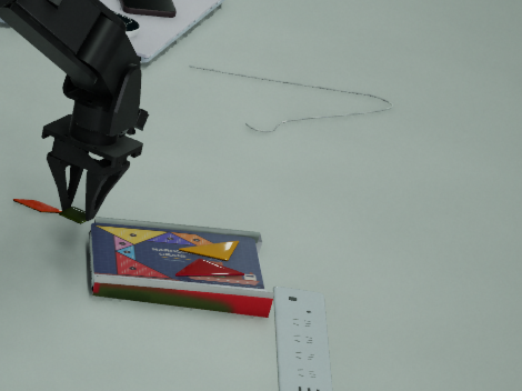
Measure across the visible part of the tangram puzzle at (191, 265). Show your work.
Physical size ≈ 19.9 cm
Edge pixels: (90, 253), (262, 274)
Apparent size = √((262 − 90)² + (274 − 253)²) = 173 px
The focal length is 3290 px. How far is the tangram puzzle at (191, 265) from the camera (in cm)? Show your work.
Depth = focal length × physical size / apparent size = 3290 × 19.9 / 173 = 378.4 cm
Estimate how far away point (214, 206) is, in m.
4.000
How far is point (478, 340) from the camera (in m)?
3.757
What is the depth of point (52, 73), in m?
4.318
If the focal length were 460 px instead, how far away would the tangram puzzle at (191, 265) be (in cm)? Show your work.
Depth = focal length × physical size / apparent size = 460 × 19.9 / 173 = 52.9 cm
